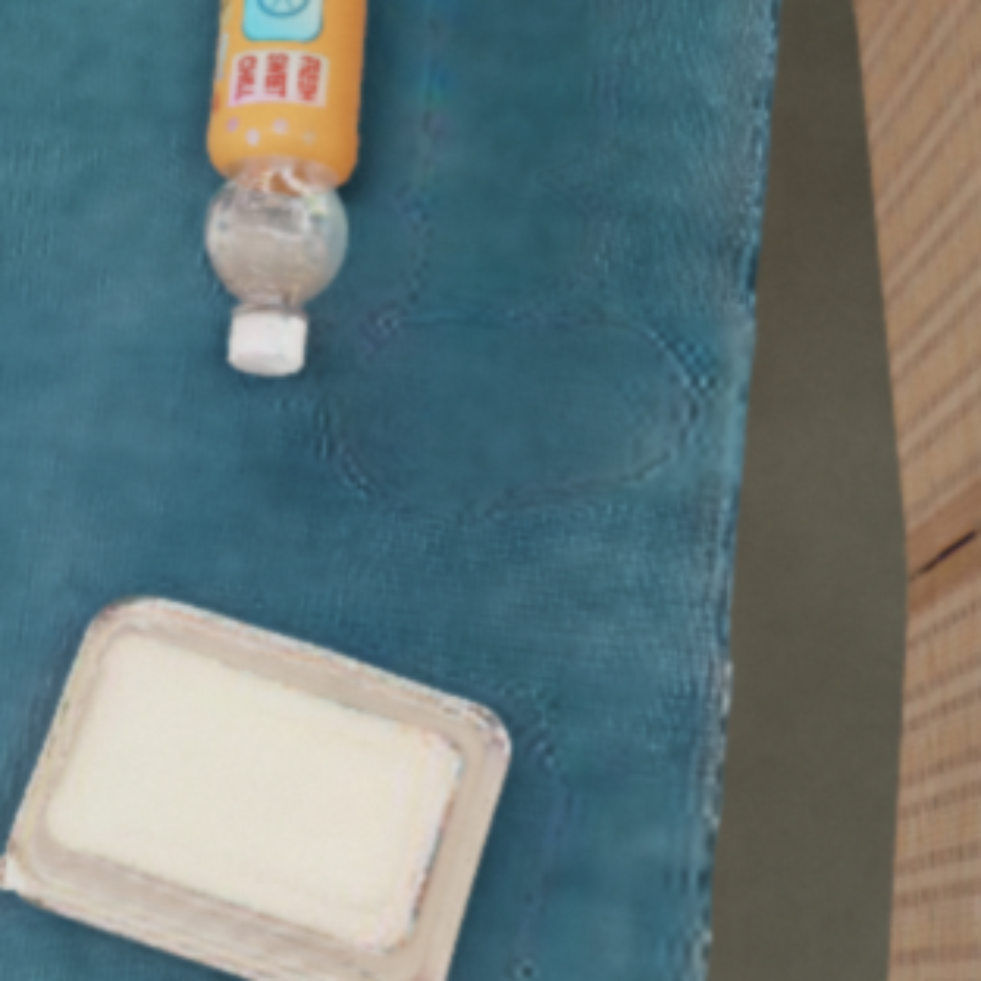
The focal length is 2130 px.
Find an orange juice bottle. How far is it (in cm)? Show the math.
Location: (286, 26)
Edges: (213, 92), (359, 102)
Span in pixels = sqrt((359 - 213)**2 + (102 - 92)**2) = 146 px
Physical span ~ 6.0 cm
Distance from the camera = focal length * physical span / span in pixels = 2130 * 6.0 / 146 = 87.5 cm
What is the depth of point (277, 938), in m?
0.785
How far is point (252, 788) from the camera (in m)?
0.778
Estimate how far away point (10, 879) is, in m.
0.814
